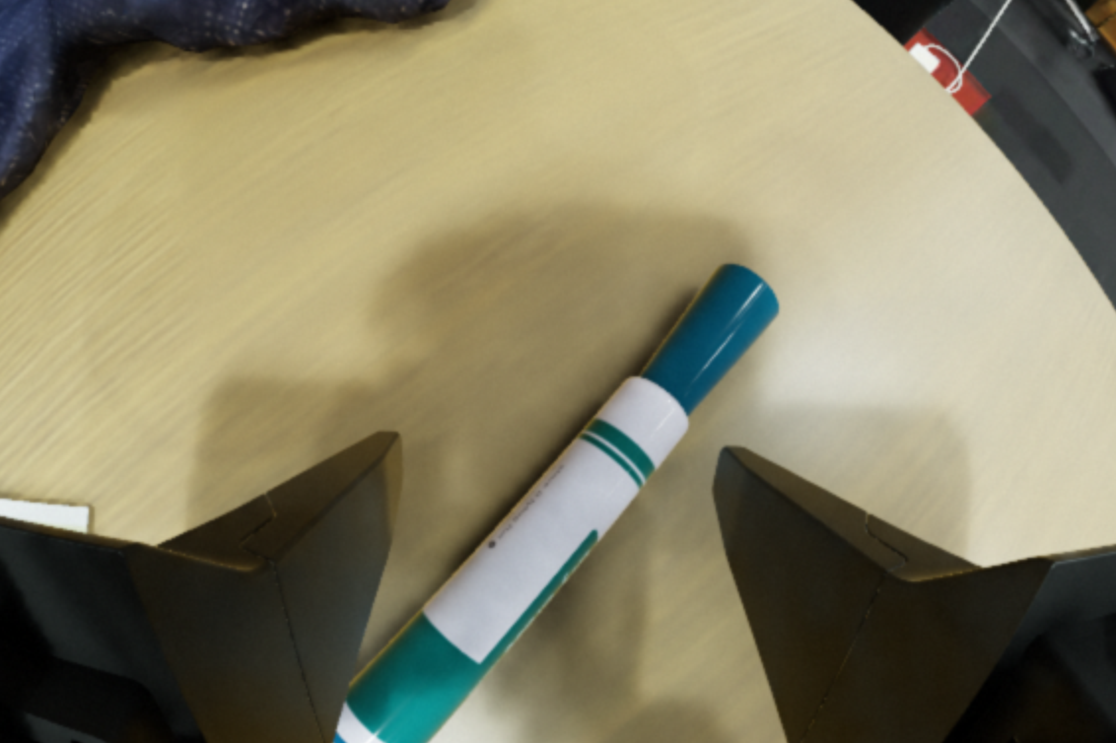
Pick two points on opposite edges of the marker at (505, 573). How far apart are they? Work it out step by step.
Physical size ≈ 1.7 cm
Endpoints: (477, 549), (544, 607)
Size in the image = √((544 - 477)² + (607 - 549)²) = 89 px
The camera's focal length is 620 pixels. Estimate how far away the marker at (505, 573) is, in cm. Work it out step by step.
Distance from the camera = focal length · physical size / size in the image = 620 · 1.7 / 89 = 11.8 cm
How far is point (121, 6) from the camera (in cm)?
11.2
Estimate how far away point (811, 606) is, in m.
0.078
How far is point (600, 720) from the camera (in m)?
0.122
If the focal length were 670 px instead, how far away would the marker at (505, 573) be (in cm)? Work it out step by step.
Distance from the camera = focal length · physical size / size in the image = 670 · 1.7 / 89 = 12.8 cm
